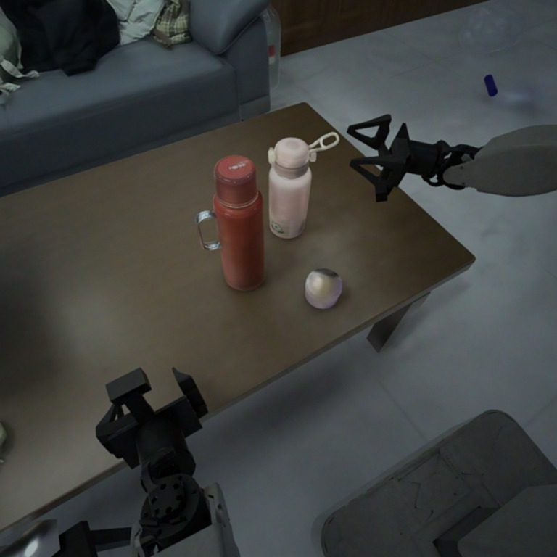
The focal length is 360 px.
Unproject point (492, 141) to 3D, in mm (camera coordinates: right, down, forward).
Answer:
(374, -239, 628)

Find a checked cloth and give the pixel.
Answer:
(172, 21)

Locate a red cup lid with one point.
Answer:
(238, 188)

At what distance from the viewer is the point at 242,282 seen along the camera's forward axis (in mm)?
692

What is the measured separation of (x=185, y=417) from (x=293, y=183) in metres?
0.434

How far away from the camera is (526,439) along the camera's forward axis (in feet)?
2.520

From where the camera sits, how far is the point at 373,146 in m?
0.705

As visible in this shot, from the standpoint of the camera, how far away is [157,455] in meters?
0.399

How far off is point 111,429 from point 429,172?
662 millimetres

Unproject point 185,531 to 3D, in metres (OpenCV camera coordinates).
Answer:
(-0.089, 0.242, 0.343)

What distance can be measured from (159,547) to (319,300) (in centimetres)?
43.4

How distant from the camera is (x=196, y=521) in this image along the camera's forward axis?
354mm

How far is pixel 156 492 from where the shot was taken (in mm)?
364

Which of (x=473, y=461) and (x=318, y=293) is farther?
(x=473, y=461)

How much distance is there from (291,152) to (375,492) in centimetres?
67.0

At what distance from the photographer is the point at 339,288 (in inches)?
26.56

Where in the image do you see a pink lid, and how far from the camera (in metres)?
[289, 165], 0.636 metres

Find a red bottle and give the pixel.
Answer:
(246,246)

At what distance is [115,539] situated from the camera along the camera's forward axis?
688mm

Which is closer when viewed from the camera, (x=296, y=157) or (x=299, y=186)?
(x=296, y=157)

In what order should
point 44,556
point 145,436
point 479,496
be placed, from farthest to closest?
point 479,496 > point 44,556 > point 145,436

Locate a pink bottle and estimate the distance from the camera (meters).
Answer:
[293,210], 0.719 meters
